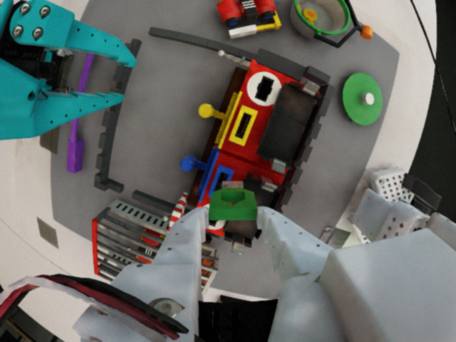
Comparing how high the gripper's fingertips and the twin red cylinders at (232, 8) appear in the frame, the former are lower.
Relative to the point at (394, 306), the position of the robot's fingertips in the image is higher.
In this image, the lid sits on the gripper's right.
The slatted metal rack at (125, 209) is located 15.5 centimetres from the end effector's fingertips.
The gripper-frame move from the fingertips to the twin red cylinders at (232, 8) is 0.6 centimetres right, 14.9 centimetres up and 8.3 centimetres forward.
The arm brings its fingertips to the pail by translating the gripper 10.8 centimetres right, 16.4 centimetres up and 9.8 centimetres forward.
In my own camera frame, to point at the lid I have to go up.
